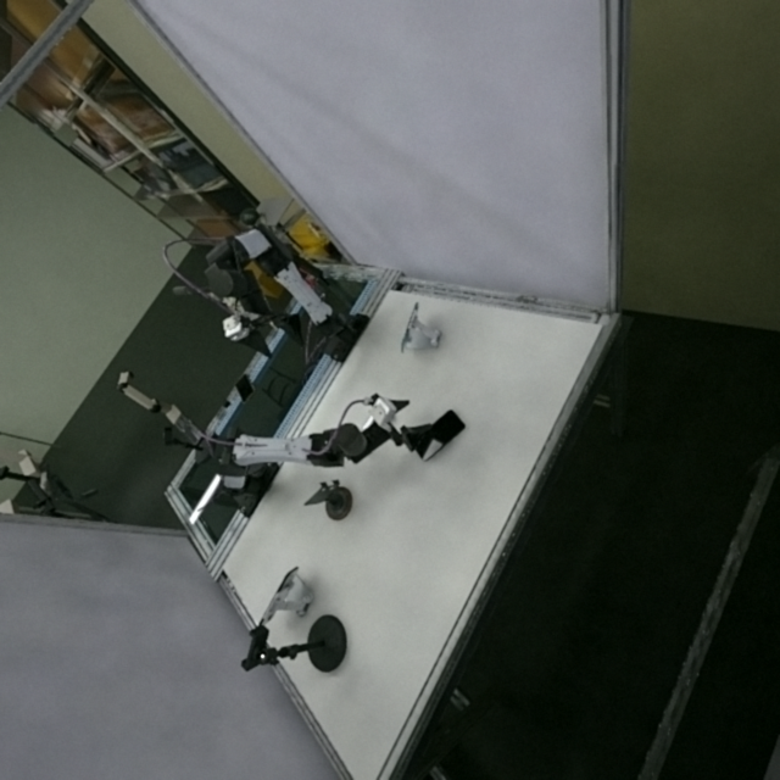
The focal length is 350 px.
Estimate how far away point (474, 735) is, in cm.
135.8
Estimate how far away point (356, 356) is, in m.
1.223
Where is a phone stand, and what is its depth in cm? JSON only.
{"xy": [299, 603], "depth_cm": 88.8}
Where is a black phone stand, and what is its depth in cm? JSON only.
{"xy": [321, 645], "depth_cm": 81.8}
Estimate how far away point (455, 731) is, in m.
0.987
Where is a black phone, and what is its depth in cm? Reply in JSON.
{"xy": [432, 444], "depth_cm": 91.9}
